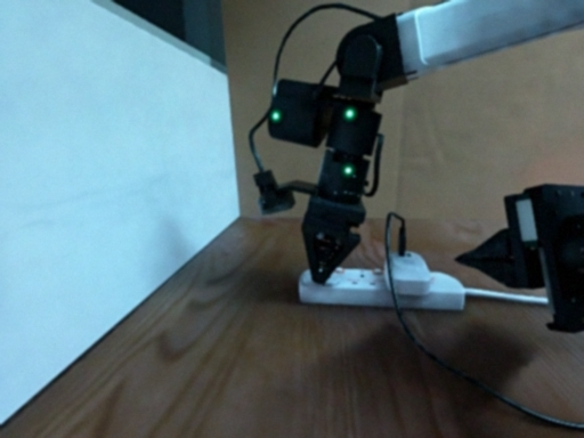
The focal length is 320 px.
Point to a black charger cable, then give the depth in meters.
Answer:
[389,258], 0.315 meters

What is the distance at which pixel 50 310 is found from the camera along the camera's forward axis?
294mm

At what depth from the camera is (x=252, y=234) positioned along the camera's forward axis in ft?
2.353

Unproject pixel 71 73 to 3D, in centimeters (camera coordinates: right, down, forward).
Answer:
(-21.7, -14.3, 31.9)

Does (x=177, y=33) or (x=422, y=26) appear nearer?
(x=422, y=26)

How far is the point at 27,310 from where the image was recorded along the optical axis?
272 mm

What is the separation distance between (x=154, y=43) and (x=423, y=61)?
0.375 metres

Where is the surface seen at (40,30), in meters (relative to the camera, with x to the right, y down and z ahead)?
(-0.222, -0.167, 0.285)

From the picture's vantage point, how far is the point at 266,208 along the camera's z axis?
38.8 centimetres

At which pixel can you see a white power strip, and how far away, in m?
(372, 281), 0.420 m

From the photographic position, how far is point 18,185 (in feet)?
0.869

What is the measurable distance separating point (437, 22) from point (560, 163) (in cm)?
66.0

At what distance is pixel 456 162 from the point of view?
0.775m

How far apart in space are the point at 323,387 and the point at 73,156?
0.323m

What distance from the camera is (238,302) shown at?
0.425 meters

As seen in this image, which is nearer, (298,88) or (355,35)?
(355,35)

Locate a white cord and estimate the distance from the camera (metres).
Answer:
(505, 297), 0.413 metres

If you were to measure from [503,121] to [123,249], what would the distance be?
814 mm

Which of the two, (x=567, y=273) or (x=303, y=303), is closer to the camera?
(x=567, y=273)

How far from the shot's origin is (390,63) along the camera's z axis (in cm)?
31.7
